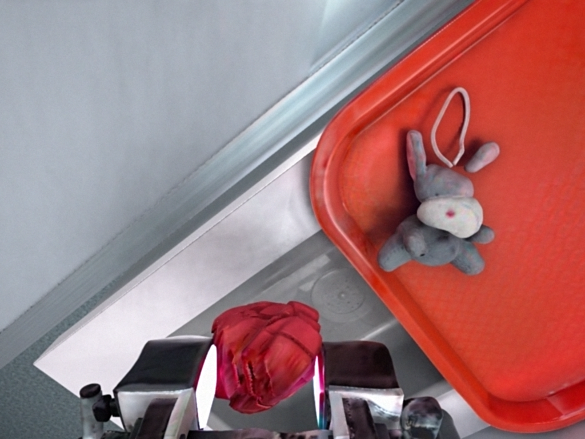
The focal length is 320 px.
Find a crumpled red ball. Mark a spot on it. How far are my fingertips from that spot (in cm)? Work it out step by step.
Where the fingertips would meet: at (266, 349), depth ≈ 14.5 cm
Crumpled red ball: at (269, 362), depth ≈ 11.9 cm
Ahead = object depth - fingertip depth = 11.9 - 14.5 = -2.6 cm
Right of the fingertips ≈ 0.3 cm
Down from the fingertips ≈ -0.6 cm
Total distance = √(ahead² + right² + down²) = √((-2.6)² + 0.3² + (-0.6)²) = 2.7 cm
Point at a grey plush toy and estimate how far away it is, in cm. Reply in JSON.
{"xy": [441, 235], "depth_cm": 17.4}
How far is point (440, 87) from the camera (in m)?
0.177
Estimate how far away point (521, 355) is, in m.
0.247
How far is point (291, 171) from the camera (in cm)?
20.1
